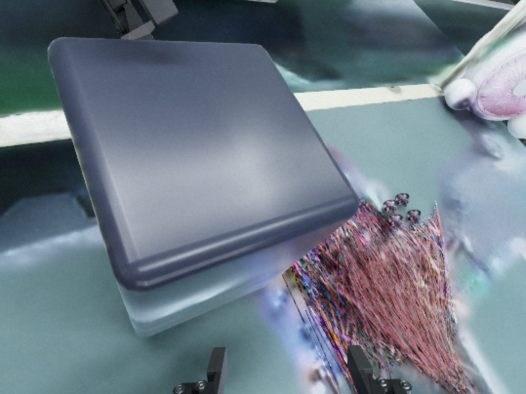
### How would the gripper need to translate, in its own coordinates, for its tips to touch the spot at pixel (274, 147)? Give it in centimetres.
left: 0.7, up: 12.1 and forward: 3.7

### From the tips of the fingers, how far forward along the approach axis is the spot at pixel (96, 347)? Give it in centimetres. Digits only.
7.7

### Determine whether the spot at pixel (96, 347) is positioned to the right of the gripper in the frame. Write 1 for yes and 0 for no.
0

